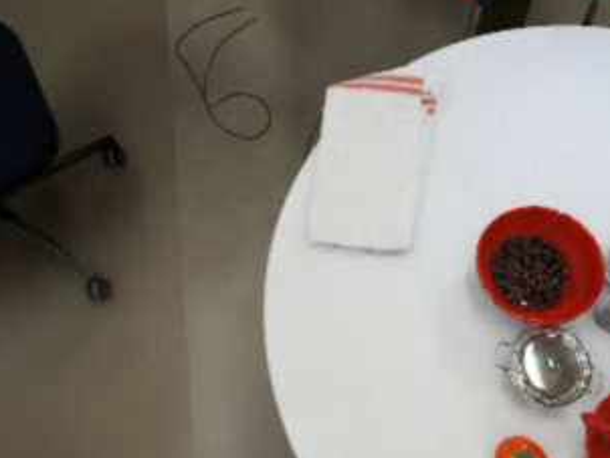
**Question:** Can you measure the white towel @ 348,180 to the point at 106,386?
a: 410.4 cm
b: 99.4 cm
c: 202.0 cm
**Answer:** b

**Question:** What's the distance to the domed steel lid @ 546,360 from the camera position?
a: 41.0 cm
b: 67.5 cm
c: 24.8 cm
**Answer:** b

**Question:** Between the beans @ 546,293 and the domed steel lid @ 546,360, what's the distance?
a: 17.0 cm
b: 7.0 cm
c: 10.9 cm
**Answer:** c

**Question:** Farther one, the point at 320,31 or the beans @ 546,293?
a: the beans @ 546,293
b: the point at 320,31
**Answer:** b

**Question:** Compute the depth of the white towel @ 348,180 in camera coordinates.
a: 215.3 cm
b: 52.5 cm
c: 84.1 cm
d: 134.5 cm
**Answer:** c

**Question:** Looking at this photo, is the point at 106,386 farther from the camera than the point at 402,323?
a: Yes
b: No
**Answer:** a

